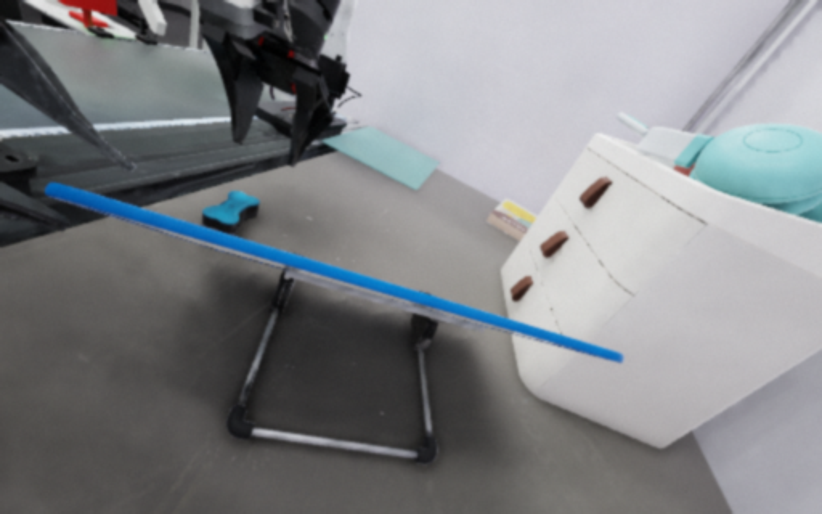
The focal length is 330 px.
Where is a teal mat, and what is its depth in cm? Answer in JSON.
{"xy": [406, 159], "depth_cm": 87.5}
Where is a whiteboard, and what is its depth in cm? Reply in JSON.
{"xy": [85, 196], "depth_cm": 12.5}
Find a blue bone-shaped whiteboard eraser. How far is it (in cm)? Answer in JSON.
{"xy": [228, 214], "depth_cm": 37.4}
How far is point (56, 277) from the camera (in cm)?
25.9
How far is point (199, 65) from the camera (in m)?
0.83
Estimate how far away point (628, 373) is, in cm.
33.1
